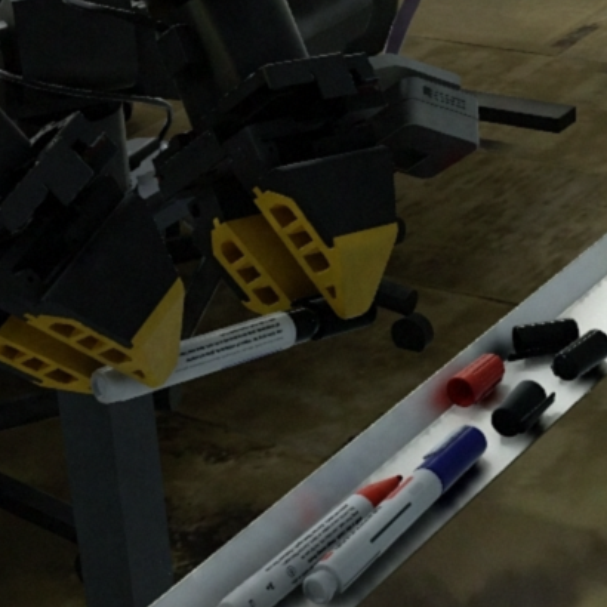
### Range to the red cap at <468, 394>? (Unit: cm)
99 cm.

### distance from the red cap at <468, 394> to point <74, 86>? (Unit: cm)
30 cm.

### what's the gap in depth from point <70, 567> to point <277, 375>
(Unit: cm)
41 cm.

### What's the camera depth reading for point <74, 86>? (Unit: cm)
114 cm.

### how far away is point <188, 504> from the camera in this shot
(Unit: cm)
251 cm.

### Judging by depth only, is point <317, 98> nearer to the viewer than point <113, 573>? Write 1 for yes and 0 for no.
1

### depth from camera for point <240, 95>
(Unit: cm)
81 cm.

